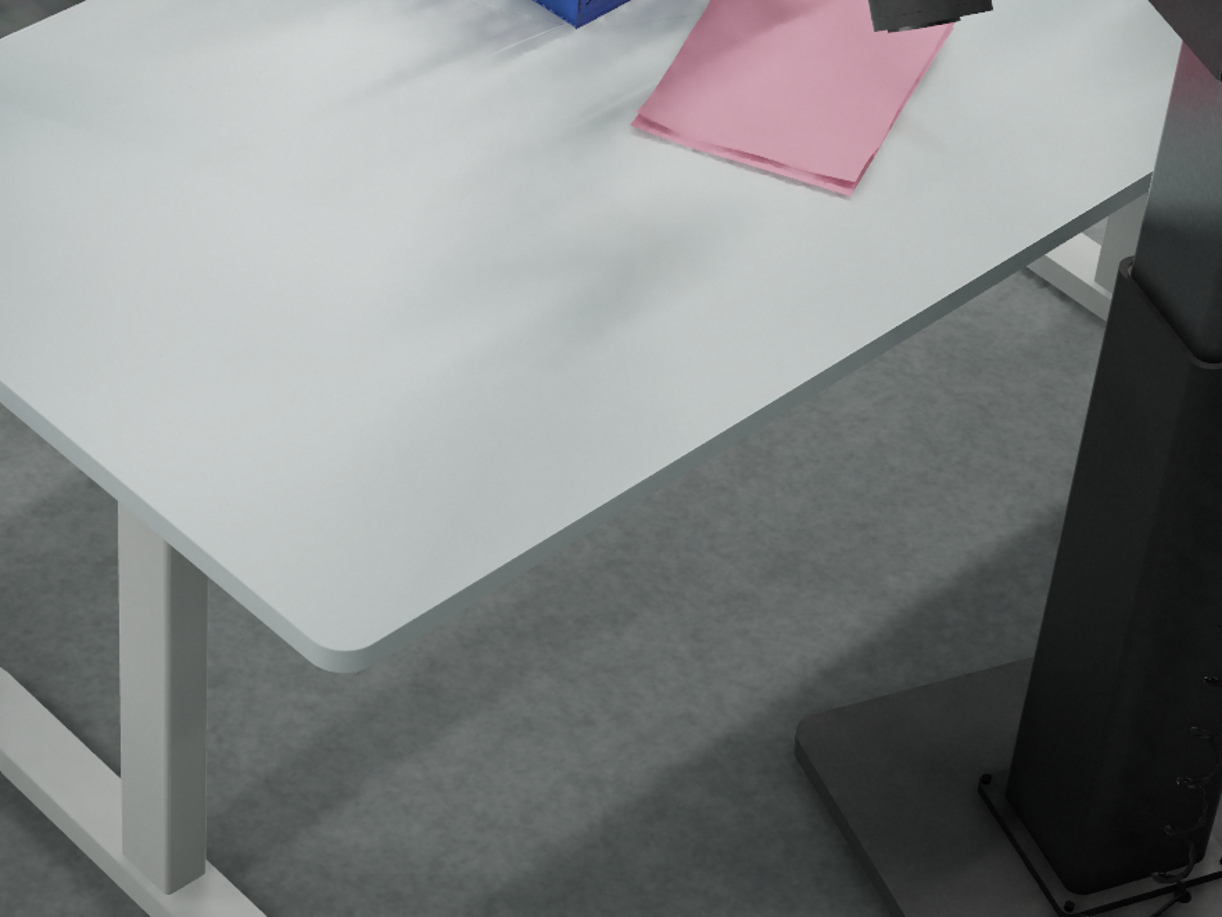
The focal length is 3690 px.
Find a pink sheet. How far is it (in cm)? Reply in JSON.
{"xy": [816, 100], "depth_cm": 341.0}
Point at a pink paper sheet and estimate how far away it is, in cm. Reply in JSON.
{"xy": [649, 125], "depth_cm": 335.6}
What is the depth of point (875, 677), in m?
3.925
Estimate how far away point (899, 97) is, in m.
3.424
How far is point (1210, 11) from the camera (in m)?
2.942
